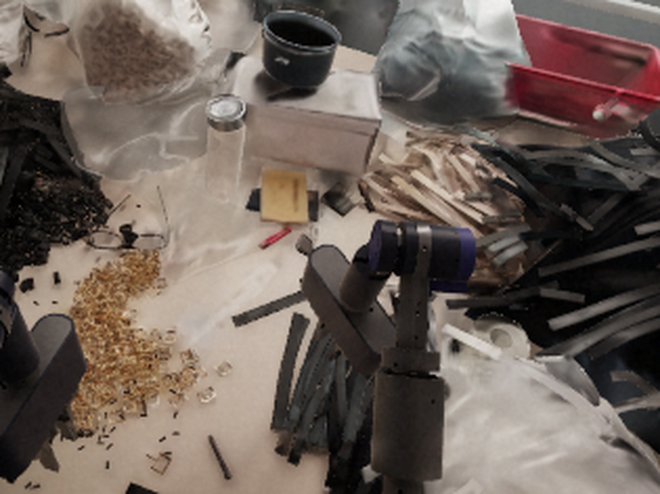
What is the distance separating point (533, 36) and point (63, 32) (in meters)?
1.113

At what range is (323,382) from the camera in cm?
110.3

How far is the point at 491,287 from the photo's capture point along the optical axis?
126.7 centimetres

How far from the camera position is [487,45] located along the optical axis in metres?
1.445

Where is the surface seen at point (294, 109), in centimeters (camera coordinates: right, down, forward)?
(-7.1, -26.6, 129.3)

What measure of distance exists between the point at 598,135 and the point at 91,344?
1189 mm

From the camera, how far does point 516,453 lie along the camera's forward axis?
997 millimetres

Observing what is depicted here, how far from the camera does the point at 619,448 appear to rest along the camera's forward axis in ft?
3.338

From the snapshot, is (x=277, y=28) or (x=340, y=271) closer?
(x=340, y=271)

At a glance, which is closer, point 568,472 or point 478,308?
point 568,472

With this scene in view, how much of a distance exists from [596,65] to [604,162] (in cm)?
53.1

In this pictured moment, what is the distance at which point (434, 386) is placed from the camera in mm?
726

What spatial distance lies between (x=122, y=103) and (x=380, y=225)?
0.724m

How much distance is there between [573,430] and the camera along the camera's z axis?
1.018 m

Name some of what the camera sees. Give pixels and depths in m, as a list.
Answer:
- dark round container (286,57): 1.284 m

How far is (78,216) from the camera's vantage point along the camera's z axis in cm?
119.5

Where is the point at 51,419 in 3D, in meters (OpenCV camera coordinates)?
(-0.317, 0.190, 0.796)

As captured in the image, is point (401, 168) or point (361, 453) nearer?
point (361, 453)
